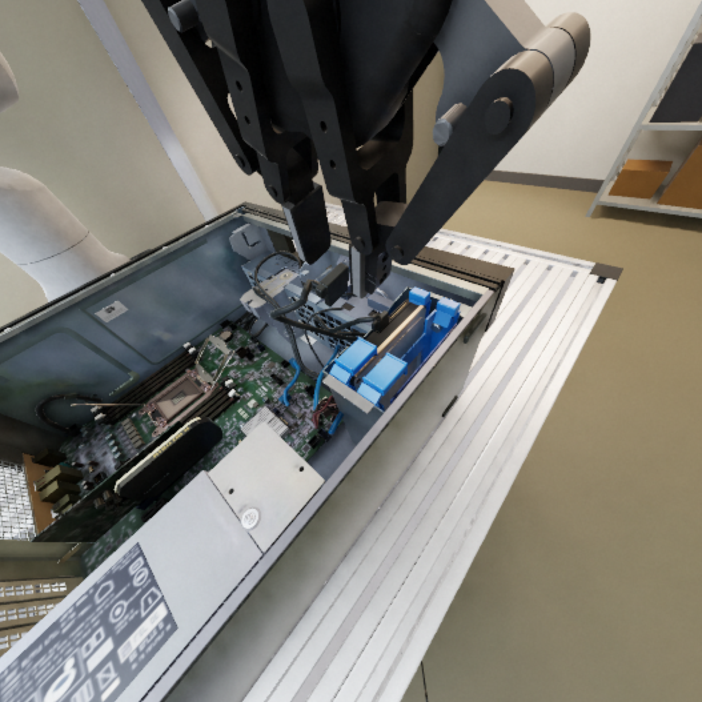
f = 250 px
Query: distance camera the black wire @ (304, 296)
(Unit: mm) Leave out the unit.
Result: 163
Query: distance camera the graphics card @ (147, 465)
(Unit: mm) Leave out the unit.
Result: 249
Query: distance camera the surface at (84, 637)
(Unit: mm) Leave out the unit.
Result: 109
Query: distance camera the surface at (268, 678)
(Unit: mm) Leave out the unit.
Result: 196
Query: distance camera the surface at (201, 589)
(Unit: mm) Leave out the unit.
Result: 114
